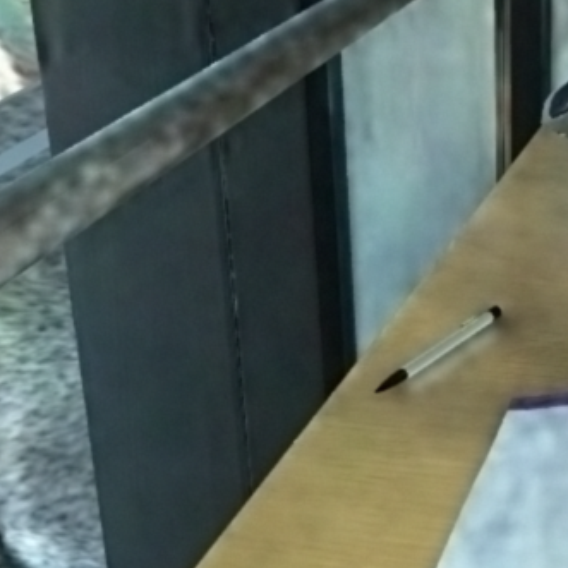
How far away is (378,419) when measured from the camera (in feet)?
2.909

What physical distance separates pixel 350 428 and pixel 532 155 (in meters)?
0.552

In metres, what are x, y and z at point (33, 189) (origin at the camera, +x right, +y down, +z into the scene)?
(-0.120, -0.045, 0.752)

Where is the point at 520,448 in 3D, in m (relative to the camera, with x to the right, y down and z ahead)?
(0.131, 0.091, 0.831)

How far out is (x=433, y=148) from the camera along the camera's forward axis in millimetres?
1527

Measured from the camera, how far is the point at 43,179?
2.506ft

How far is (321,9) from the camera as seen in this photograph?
1116 mm

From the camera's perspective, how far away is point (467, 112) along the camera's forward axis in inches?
59.07

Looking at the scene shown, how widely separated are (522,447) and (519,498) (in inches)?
2.20

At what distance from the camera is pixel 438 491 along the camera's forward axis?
2.629 ft

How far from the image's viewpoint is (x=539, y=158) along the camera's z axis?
1.348 m

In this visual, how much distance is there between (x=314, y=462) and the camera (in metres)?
0.843

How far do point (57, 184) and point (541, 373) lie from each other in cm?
33.3

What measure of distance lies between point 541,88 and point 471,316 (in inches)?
61.94
